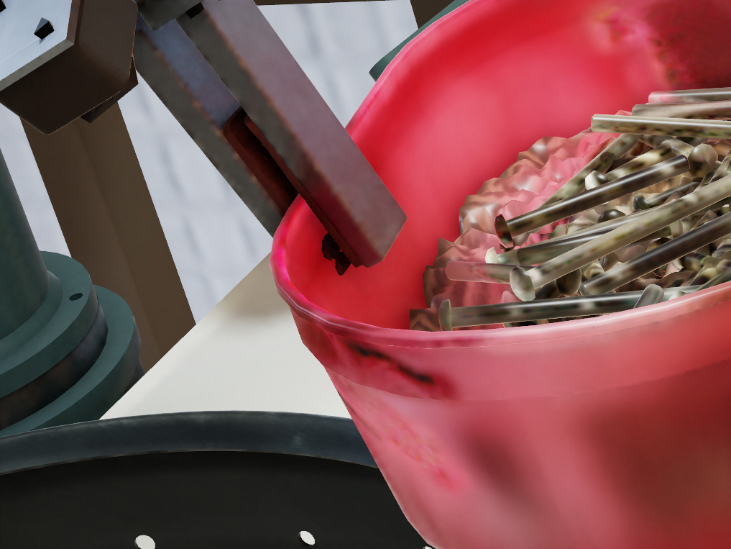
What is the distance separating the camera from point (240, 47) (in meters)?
0.554

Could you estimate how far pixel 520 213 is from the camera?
622 mm

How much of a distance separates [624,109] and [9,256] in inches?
22.10

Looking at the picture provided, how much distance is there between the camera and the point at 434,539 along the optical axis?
54.3 cm

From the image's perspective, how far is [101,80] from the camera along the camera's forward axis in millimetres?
515

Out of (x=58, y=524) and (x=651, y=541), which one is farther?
(x=58, y=524)

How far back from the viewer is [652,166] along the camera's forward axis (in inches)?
23.62

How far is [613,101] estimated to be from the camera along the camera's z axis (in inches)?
25.90

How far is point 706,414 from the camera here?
1.620 feet

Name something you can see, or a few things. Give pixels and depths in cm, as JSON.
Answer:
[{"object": "long screw", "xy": [478, 315], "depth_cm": 55.9}]

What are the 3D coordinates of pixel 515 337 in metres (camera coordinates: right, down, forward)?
(0.027, 0.011, 0.485)

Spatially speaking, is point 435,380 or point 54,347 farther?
point 54,347

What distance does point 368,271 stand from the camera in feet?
1.919

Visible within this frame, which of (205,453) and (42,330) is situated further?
(42,330)

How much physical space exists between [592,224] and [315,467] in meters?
0.143

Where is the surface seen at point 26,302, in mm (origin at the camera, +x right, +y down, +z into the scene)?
(-147, 12, 1186)

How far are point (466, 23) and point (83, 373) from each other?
579 millimetres

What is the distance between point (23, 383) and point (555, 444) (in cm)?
69.2
